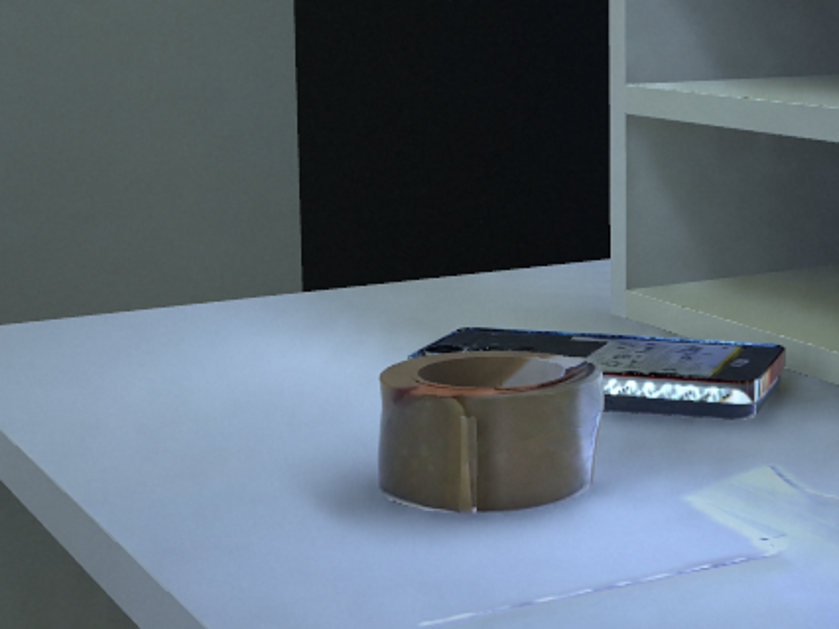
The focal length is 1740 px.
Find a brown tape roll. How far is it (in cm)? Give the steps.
Position in the image: (450, 462)
Opposite edges: (378, 431), (598, 431)
Apparent size = 598 − 378 = 220 px
Actual size ≈ 8.3 cm
Distance from the camera = focal length × actual size ÷ apparent size = 1740 × 8.3 ÷ 220 = 65.6 cm
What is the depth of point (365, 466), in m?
0.701
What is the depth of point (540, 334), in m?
0.865
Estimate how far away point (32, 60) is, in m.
1.711
